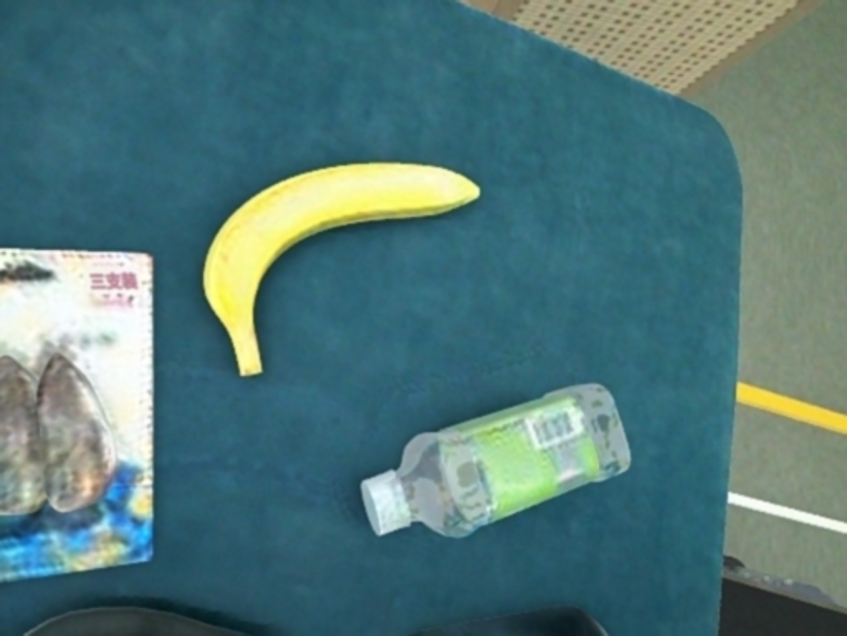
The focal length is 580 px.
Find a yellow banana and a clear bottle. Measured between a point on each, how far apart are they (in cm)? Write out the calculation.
Yellow banana: at (359, 196), depth ≈ 35.3 cm
Clear bottle: at (488, 464), depth ≈ 32.4 cm
Gap across the image ≈ 17.2 cm
Depth gap = 35.3 − 32.4 = 2.9 cm
Distance = √(gap across the image² + depth gap²) = √(17.2² + 2.9²) = 17.4 cm
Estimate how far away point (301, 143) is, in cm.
38.1
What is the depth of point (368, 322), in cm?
37.3
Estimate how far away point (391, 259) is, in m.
0.39
